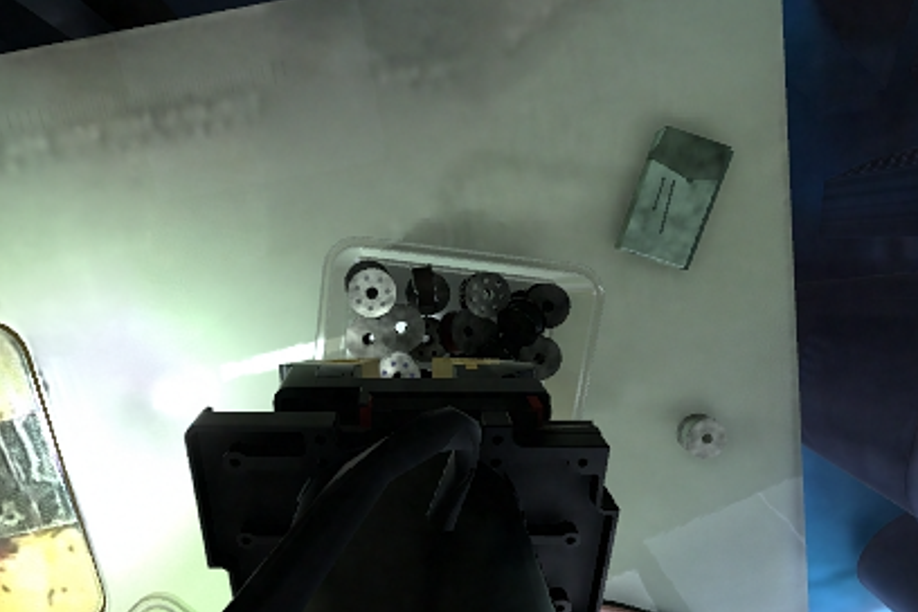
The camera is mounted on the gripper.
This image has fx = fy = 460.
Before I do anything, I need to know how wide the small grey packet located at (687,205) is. 4 cm
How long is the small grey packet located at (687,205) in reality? 6 cm
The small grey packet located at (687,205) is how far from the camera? 22 cm
